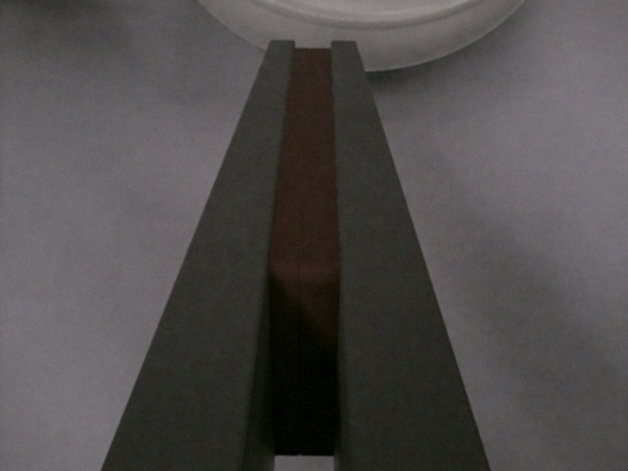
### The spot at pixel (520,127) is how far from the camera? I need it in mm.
Roughly 216 mm

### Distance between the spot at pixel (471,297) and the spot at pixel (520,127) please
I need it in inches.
Roughly 2.3 in

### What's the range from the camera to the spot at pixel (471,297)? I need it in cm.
Roughly 20.1 cm

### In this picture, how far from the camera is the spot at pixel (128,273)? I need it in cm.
Roughly 20.3 cm

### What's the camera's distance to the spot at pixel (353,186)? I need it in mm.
Roughly 54 mm

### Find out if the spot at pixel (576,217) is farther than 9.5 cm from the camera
Yes

